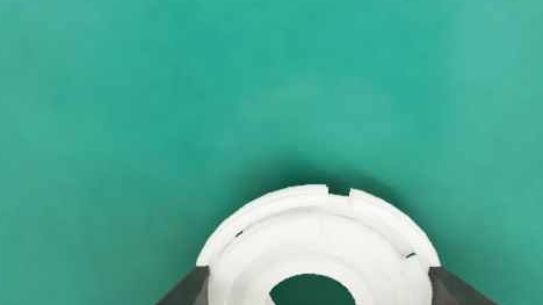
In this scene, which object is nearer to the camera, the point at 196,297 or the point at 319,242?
the point at 196,297

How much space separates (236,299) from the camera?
0.178 meters

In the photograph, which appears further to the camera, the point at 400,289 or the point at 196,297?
the point at 400,289

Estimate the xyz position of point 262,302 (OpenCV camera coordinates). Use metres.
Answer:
(-0.002, 0.032, 0.175)

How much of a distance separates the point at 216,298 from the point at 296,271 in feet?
0.057

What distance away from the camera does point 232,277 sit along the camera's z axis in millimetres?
167

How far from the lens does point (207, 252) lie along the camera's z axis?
170 millimetres

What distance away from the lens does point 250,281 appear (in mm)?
175

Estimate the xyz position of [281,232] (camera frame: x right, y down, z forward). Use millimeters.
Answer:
(2, 16, 162)

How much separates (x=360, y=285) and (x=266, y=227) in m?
0.025

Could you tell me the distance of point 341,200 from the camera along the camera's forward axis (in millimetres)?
170

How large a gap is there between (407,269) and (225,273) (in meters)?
0.036

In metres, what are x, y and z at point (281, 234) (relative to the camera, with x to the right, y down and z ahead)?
(0.002, 0.016, 0.162)

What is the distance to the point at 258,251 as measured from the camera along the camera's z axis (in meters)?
0.164

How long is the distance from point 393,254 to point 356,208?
0.013 metres

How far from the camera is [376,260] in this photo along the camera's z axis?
170mm

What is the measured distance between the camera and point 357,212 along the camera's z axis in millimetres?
171

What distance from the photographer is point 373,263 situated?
0.172m

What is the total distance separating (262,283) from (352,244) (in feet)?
0.068
